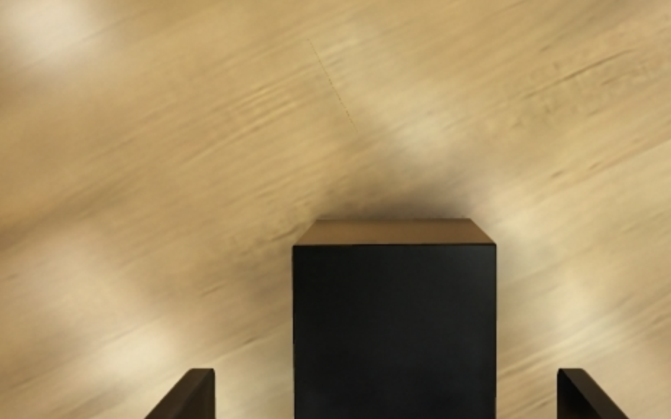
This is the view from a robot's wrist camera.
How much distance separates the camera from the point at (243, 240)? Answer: 283 millimetres
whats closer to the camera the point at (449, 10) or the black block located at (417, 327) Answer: The black block located at (417, 327)
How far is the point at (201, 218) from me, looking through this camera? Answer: 283 millimetres
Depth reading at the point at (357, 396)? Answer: 215 millimetres
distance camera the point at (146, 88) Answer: 279 millimetres
